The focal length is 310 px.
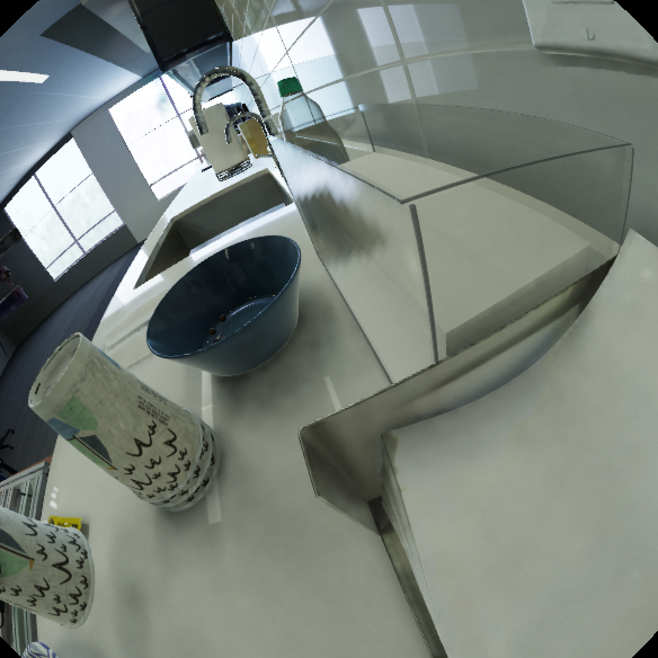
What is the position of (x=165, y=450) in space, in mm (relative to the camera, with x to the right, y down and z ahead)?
(-110, 81, 173)

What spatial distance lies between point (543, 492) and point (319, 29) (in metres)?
0.51

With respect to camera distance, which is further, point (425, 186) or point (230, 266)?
point (230, 266)

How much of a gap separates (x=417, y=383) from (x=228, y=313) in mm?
306

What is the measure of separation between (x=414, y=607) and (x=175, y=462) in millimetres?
175

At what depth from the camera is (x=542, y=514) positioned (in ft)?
0.23

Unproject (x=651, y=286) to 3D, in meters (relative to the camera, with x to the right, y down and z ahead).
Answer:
(0.121, -0.017, 0.068)

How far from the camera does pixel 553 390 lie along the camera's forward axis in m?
0.10

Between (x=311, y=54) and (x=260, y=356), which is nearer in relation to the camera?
(x=260, y=356)

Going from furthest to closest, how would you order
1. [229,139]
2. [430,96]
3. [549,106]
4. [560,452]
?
[229,139] → [430,96] → [549,106] → [560,452]

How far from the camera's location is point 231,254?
1.129 ft

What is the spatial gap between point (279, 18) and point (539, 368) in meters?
0.65

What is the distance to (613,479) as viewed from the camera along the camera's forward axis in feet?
0.21

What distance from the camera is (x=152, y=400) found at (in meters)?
0.18

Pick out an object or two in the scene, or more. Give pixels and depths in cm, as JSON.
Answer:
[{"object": "paper cup", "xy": [110, 403], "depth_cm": 14.5}, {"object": "large chrome faucet", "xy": [202, 83], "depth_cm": 59.2}, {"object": "blue bowl", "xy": [264, 272], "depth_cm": 34.4}]

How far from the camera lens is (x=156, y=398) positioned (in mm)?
186

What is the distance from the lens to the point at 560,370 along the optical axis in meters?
0.10

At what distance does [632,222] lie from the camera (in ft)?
0.30
